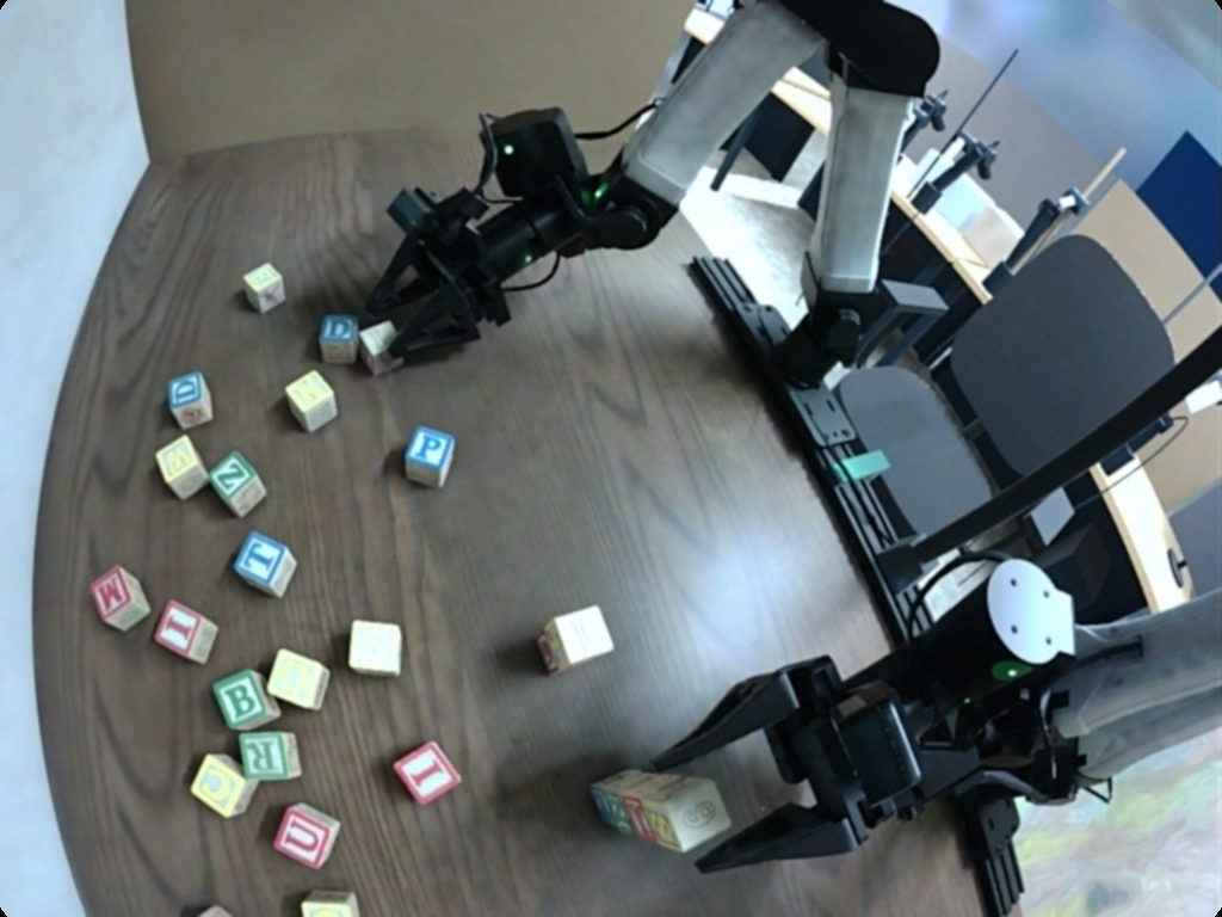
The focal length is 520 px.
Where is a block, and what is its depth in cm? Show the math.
Position in the image: (573, 641)
Endpoints: (571, 613), (586, 661)
Size in pixels = sqrt((586 - 571)^2 + (661 - 613)^2) = 50 px
Real size ≈ 3.1 cm
Distance = focal length * real size / size in pixels = 520 * 3.1 / 50 = 32.2 cm
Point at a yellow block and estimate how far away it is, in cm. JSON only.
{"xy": [221, 780], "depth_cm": 20.8}
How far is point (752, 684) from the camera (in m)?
0.253
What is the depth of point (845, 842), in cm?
18.9
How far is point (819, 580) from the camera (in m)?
0.463
